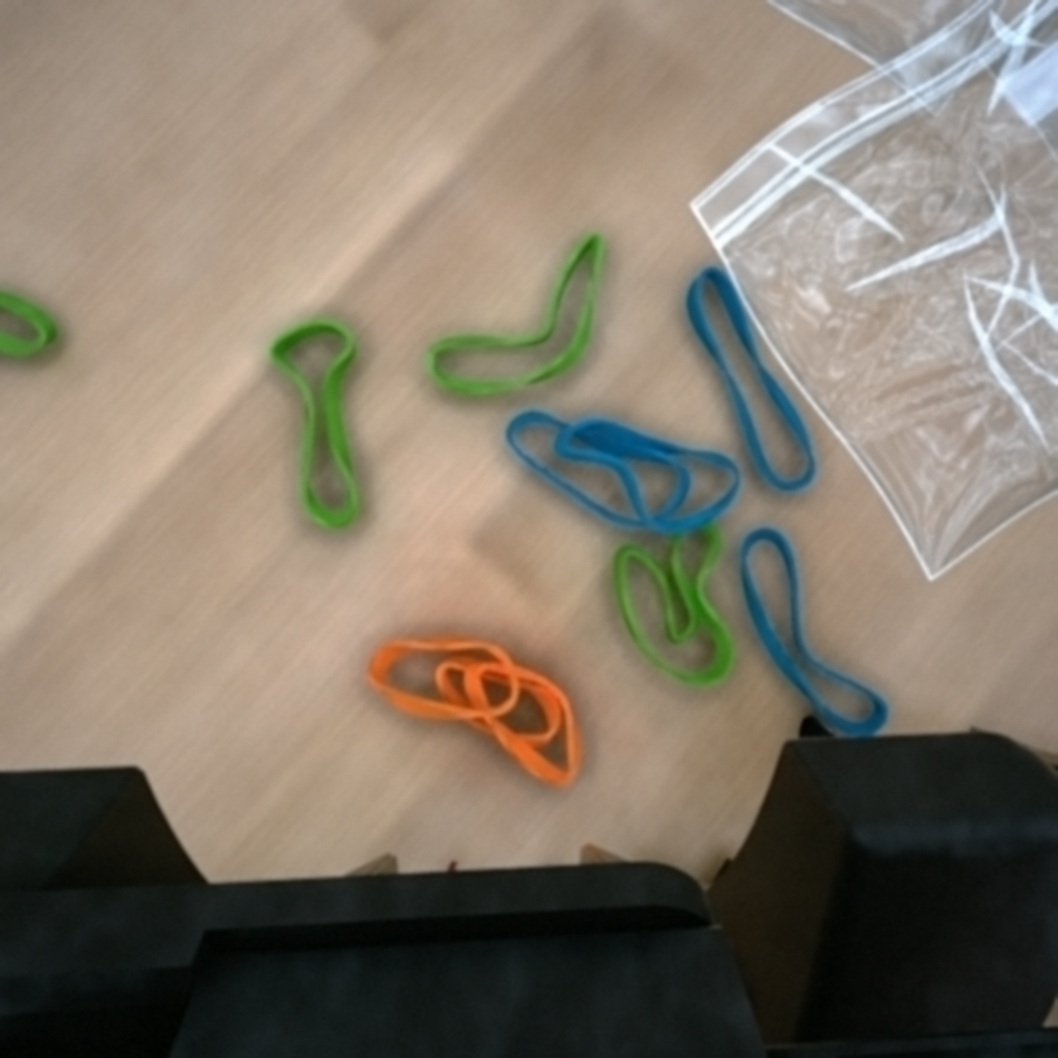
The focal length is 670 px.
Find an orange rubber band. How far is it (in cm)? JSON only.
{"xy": [432, 710], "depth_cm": 20.3}
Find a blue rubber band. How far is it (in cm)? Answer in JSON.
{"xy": [873, 726], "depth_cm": 22.2}
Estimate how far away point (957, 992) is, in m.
0.05
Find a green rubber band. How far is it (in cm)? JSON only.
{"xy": [331, 521], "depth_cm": 20.6}
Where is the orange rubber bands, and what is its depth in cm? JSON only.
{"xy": [531, 761], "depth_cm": 20.4}
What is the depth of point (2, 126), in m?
0.22
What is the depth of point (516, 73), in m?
0.23
